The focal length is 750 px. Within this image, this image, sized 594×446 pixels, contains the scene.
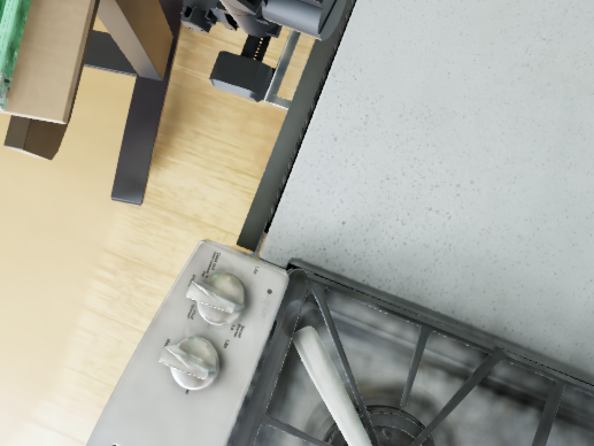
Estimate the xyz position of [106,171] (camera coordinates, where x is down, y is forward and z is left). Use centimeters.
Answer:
(-11.6, 168.3, 43.8)

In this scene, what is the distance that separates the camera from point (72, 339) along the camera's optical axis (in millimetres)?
1673

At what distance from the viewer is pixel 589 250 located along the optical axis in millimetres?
804

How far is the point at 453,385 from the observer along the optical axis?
32.60 inches

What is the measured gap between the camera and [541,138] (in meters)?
0.805

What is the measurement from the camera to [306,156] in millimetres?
796

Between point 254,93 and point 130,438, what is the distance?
38.0cm

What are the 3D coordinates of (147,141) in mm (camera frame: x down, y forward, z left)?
(-170, 1552, 315)

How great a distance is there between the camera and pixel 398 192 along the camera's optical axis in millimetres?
799

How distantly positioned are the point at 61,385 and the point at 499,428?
1122 millimetres

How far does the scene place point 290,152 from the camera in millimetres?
839

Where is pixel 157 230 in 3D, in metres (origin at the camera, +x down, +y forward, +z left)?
(0.017, 1.684, 0.316)

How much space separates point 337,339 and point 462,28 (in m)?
0.349

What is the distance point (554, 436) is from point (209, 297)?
0.380m

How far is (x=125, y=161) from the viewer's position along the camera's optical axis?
1554mm

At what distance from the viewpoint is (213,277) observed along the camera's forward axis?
773 mm

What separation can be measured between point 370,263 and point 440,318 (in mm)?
87

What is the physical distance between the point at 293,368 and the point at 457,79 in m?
0.347
